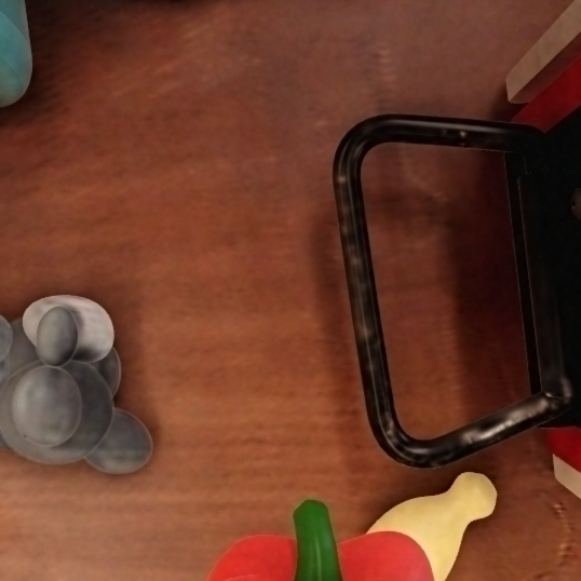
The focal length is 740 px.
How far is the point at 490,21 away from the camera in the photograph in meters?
0.250

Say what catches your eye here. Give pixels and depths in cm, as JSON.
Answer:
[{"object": "grey plush mouse", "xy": [51, 407], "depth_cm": 21.0}, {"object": "drawer", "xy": [580, 196], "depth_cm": 18.8}]

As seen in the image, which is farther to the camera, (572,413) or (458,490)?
(458,490)

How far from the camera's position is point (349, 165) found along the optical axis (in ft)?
0.686

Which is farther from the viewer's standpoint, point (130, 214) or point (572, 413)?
point (130, 214)

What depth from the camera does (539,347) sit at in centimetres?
20.6

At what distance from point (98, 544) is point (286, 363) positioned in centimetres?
8.9

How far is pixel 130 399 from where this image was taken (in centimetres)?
25.2

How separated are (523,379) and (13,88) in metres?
0.187

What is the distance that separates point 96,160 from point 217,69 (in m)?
0.051

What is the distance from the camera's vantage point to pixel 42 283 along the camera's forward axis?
253 mm

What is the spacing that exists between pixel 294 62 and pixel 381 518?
15.3 centimetres

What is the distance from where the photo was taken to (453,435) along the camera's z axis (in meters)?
0.208

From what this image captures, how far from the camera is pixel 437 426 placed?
25.0 centimetres

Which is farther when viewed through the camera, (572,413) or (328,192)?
(328,192)

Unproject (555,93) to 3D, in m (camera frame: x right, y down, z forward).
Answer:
(0.073, -0.054, 0.204)

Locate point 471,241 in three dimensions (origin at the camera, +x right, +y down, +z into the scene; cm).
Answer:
(6.1, -1.7, 25.0)

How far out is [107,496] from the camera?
25.2 centimetres
